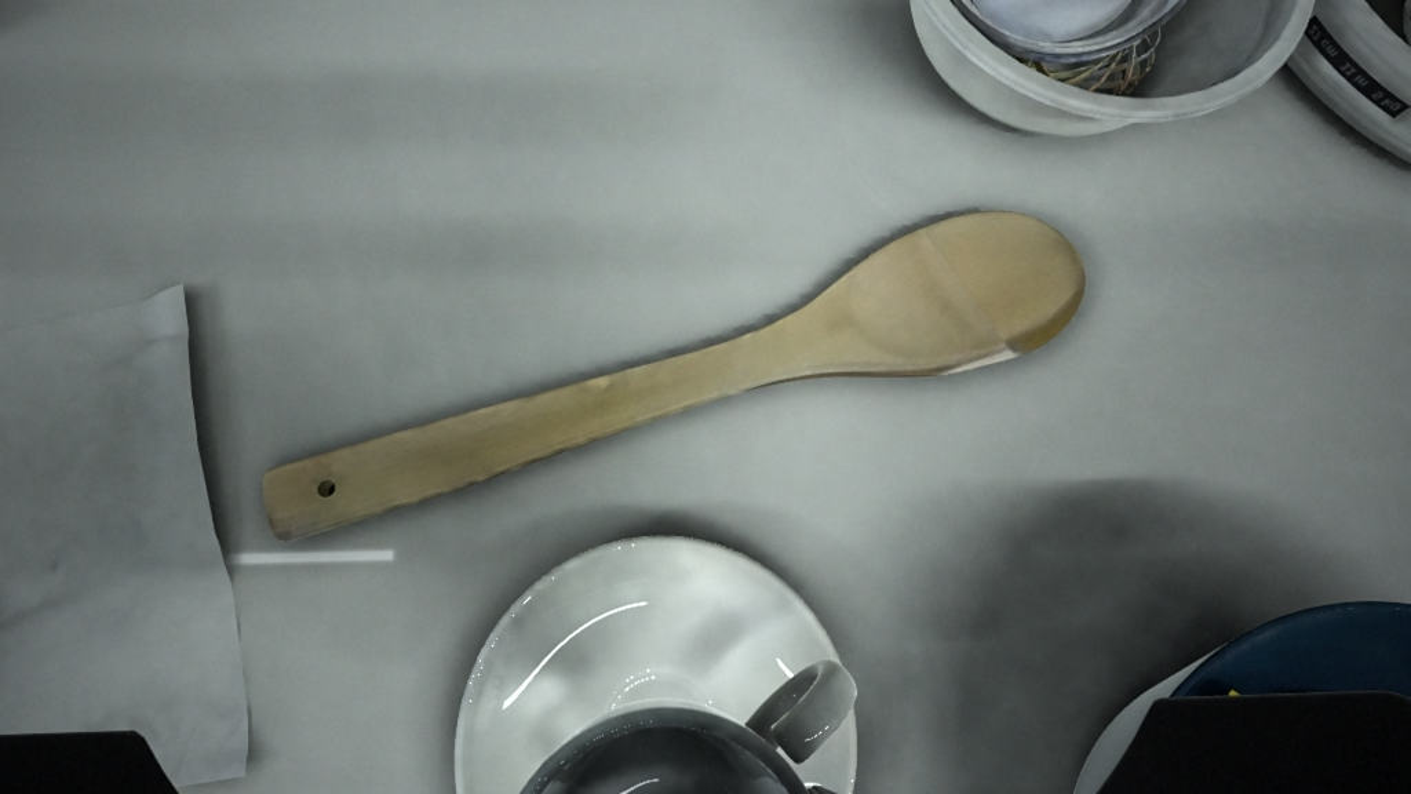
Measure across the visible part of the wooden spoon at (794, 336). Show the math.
True size ≈ 30.1 cm
Edge pixels: (263, 477), (1082, 261)
Size in the image = sqrt((1082 - 263)^2 + (477 - 261)^2) = 847 px
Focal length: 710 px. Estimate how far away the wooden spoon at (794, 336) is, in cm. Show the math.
Distance from the camera = focal length * true size / size in the image = 710 * 30.1 / 847 = 25.2 cm
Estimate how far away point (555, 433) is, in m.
0.245
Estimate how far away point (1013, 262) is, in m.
0.271
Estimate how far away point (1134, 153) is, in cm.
29.5
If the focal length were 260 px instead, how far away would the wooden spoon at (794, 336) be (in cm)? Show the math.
Distance from the camera = focal length * true size / size in the image = 260 * 30.1 / 847 = 9.2 cm
